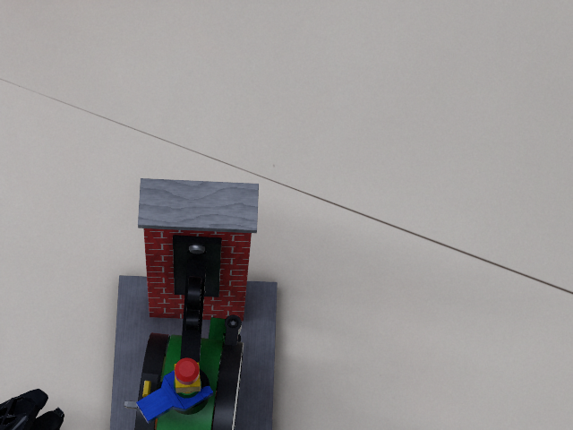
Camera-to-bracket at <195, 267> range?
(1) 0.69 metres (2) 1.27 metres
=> 2
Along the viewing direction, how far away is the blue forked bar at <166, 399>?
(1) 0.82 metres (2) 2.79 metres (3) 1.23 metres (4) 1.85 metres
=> 3
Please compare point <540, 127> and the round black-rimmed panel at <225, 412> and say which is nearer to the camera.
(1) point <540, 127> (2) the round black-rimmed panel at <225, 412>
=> 2
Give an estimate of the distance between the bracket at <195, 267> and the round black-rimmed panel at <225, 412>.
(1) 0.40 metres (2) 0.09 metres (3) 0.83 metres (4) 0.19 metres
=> 2
